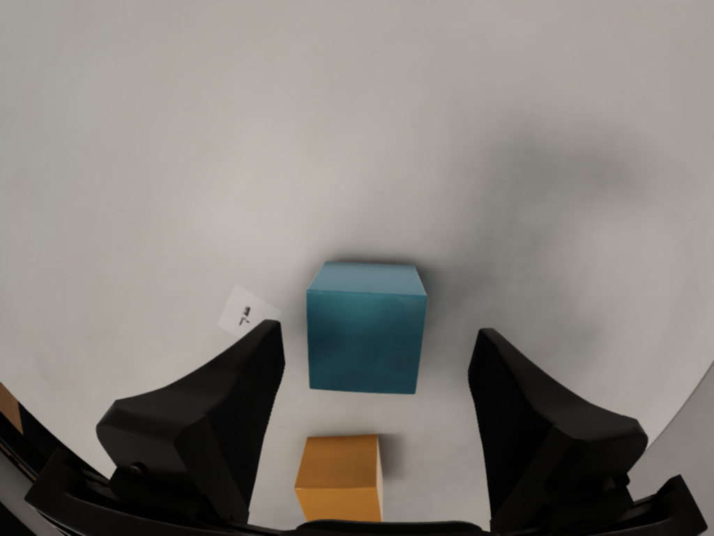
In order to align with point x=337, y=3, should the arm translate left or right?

It's left for point x=337, y=3.

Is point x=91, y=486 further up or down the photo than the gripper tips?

Point x=91, y=486 is further down in the photo.

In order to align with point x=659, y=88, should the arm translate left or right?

It's right for point x=659, y=88.

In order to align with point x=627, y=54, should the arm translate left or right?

It's right for point x=627, y=54.

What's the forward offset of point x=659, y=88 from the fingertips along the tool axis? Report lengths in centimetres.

That'd be 5.5 centimetres.

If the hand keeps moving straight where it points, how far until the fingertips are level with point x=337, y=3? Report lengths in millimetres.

Still 57 millimetres.

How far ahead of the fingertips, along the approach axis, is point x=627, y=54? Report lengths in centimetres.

5.7 centimetres from the fingertips.

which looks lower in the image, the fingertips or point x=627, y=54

The fingertips are lower in the image.

